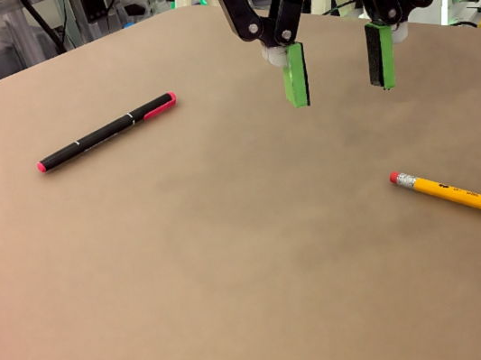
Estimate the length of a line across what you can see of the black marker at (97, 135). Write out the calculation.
Physical size ≈ 9.6 cm
Endpoints: (38, 168), (141, 112)
Size in the image = √((141 − 38)² + (168 − 112)²) = 117 px
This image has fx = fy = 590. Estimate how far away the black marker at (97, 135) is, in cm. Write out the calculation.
Depth = focal length × physical size ÷ size in the image = 590 × 9.6 ÷ 117 = 48.4 cm
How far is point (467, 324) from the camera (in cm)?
25.2
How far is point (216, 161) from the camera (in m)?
0.42
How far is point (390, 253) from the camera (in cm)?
29.9
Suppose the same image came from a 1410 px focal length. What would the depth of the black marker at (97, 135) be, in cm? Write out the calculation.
Depth = focal length × physical size ÷ size in the image = 1410 × 9.6 ÷ 117 = 115.7 cm
